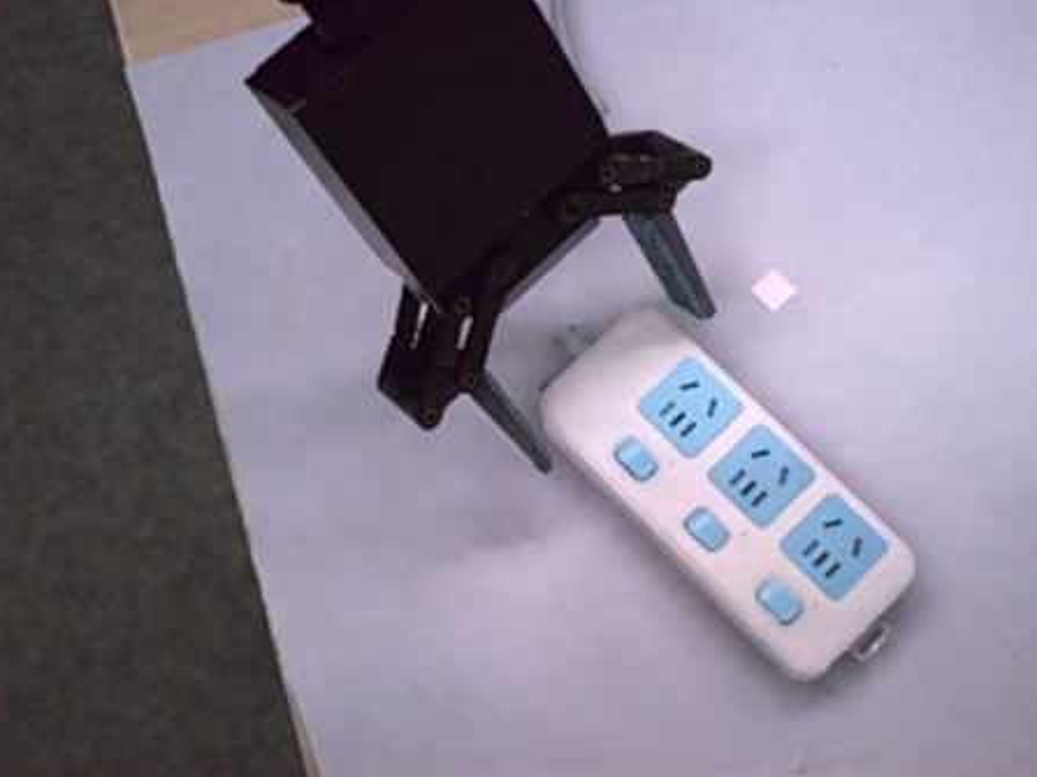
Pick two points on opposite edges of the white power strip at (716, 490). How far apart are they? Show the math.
Physical size ≈ 7.3 cm
Edges: (659, 548), (781, 425)
Size in pixels = sqrt((781 - 659)^2 + (548 - 425)^2) = 173 px
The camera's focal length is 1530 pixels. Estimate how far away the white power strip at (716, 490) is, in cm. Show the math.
Depth = focal length * physical size / size in pixels = 1530 * 7.3 / 173 = 64.6 cm
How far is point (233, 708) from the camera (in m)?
1.28
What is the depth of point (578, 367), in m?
0.66
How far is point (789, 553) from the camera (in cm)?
63.1
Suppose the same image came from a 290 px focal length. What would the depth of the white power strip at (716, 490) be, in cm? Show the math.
Depth = focal length * physical size / size in pixels = 290 * 7.3 / 173 = 12.2 cm
